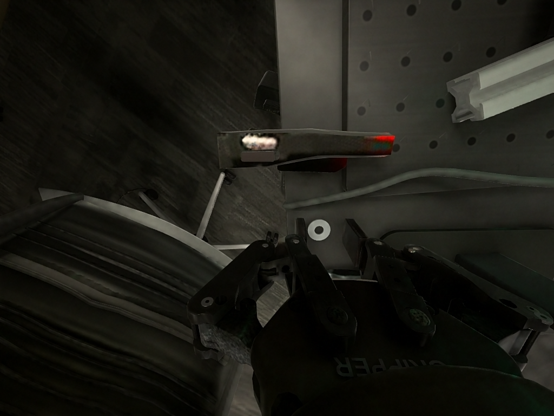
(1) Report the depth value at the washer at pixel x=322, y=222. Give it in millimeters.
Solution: Approx. 173 mm.
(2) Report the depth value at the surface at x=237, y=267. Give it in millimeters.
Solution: Approx. 102 mm.
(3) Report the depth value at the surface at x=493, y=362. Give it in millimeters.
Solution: Approx. 63 mm.
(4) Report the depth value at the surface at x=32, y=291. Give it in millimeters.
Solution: Approx. 305 mm.
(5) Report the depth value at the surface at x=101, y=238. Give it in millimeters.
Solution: Approx. 408 mm.
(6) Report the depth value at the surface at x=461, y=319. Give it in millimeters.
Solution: Approx. 82 mm.
